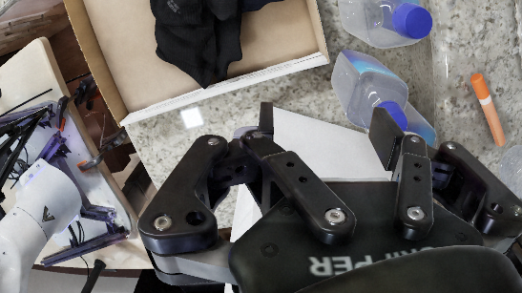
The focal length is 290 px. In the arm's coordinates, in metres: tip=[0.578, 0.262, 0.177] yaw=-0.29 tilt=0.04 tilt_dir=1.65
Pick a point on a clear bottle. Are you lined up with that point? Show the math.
Clear bottle: pixel (374, 6)
Going straight down, the gripper lands at: (298, 47)
Error right in the image ≈ 0.055 m
Error up in the image ≈ 0.068 m
Image right, in the arm's axes = (cos(yaw), sin(yaw)) = (cos(-0.29), sin(-0.29)) = (0.958, -0.286)
Image up, in the arm's axes = (-sin(yaw), cos(yaw)) = (0.286, 0.958)
Move = error right · image right + error up · image up = 0.055 · (0.958, -0.286) + 0.068 · (0.286, 0.958) = (0.072, 0.049) m
New position = tip + move = (0.578, 0.262) + (0.072, 0.049) = (0.650, 0.311) m
Distance to move = √(0.072² + 0.049²) = 0.087 m
Lined up (within 0.02 m)? 0.087 ≥ 0.02, so no
